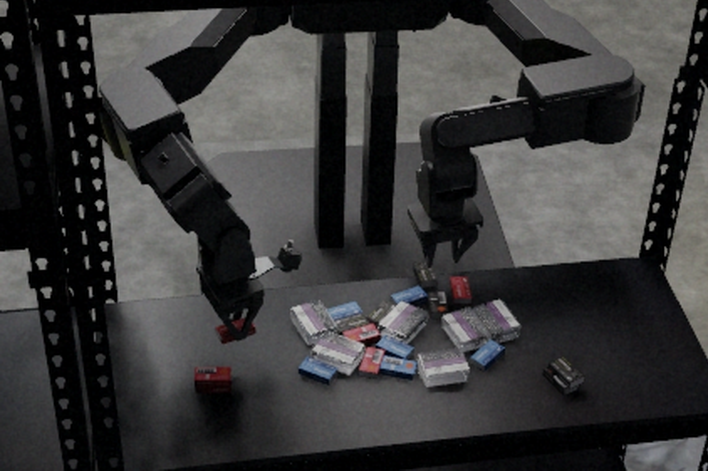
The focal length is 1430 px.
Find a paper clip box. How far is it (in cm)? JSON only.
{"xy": [465, 337], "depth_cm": 212.6}
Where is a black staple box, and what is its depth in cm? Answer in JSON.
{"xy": [559, 366], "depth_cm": 208.7}
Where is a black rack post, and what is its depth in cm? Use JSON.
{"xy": [74, 258], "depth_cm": 166.4}
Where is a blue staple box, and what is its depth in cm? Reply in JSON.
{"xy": [478, 357], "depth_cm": 211.1}
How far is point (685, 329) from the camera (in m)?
2.205
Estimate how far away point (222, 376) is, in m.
2.034
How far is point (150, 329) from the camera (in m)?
2.139
